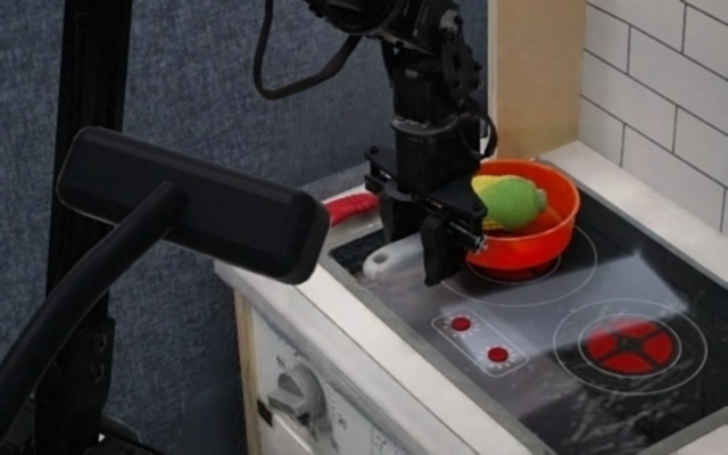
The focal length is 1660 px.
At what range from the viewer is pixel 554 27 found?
44.36 inches

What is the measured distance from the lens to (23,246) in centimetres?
119.5

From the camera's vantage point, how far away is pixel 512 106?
114.2cm

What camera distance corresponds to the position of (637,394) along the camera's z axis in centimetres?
95.8

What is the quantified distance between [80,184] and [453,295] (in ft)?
1.767

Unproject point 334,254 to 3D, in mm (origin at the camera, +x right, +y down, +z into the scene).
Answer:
(-19, 18, 1085)

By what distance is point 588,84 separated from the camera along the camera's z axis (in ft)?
3.818

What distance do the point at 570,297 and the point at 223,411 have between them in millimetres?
425

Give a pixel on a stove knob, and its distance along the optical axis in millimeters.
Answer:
[307,411], 1052 millimeters

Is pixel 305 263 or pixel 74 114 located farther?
pixel 74 114

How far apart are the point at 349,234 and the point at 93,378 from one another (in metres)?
0.407

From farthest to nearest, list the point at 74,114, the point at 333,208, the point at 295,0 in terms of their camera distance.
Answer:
the point at 295,0 > the point at 333,208 > the point at 74,114

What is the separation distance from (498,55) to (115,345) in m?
0.386

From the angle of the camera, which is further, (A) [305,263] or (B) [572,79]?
(B) [572,79]

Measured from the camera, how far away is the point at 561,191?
3.518ft

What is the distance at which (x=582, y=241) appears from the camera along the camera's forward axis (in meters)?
1.086

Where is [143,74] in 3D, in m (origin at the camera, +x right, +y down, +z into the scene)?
(-0.159, -0.110, 1.194)

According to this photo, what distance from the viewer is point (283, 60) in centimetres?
125.8
